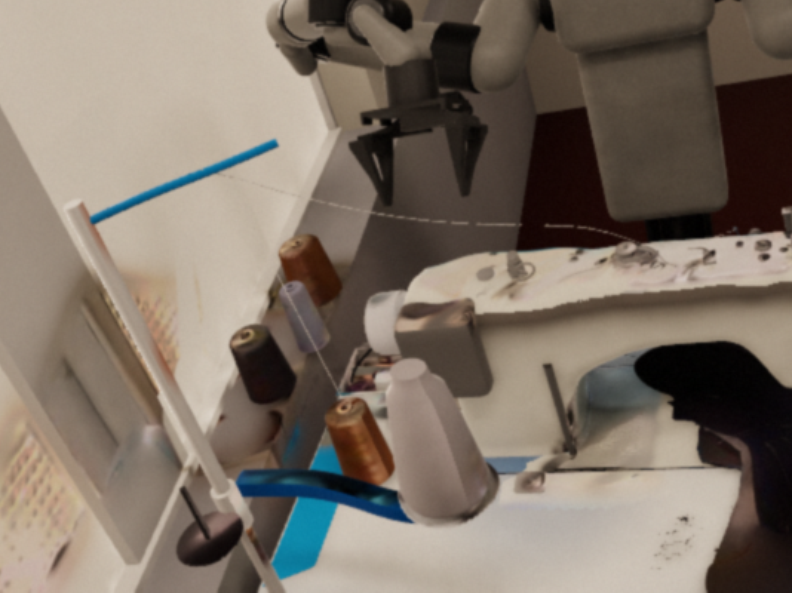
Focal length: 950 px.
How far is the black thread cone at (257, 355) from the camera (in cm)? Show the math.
Real size ≈ 11.7 cm
Edges: (243, 327), (279, 400)
Size in pixels = √((279 − 243)² + (400 − 327)²) = 81 px
Distance = focal length × real size ÷ size in pixels = 950 × 11.7 ÷ 81 = 137.2 cm
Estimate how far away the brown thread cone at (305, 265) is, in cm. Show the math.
Real size ≈ 12.1 cm
Edges: (291, 237), (325, 303)
Size in pixels = √((325 − 291)² + (303 − 237)²) = 74 px
Distance = focal length × real size ÷ size in pixels = 950 × 12.1 ÷ 74 = 155.3 cm
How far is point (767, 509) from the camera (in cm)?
98.4
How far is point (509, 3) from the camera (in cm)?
123.2
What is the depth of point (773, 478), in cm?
101.5
